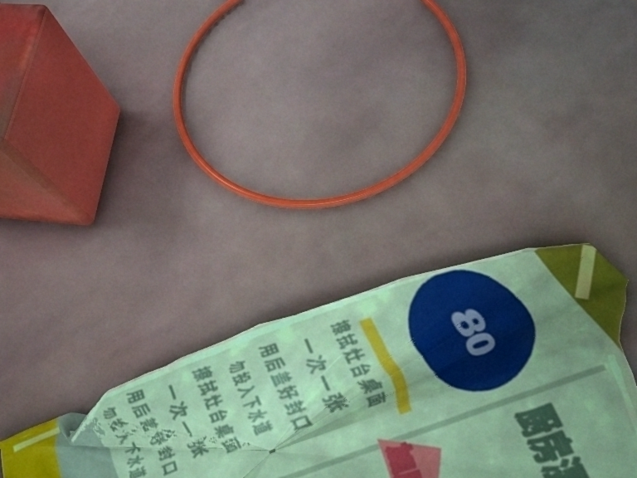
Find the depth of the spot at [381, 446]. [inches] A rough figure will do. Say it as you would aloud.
Eight inches.
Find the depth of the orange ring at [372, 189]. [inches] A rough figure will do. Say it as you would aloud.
Ten inches.
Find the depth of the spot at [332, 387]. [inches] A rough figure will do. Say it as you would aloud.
Eight inches.
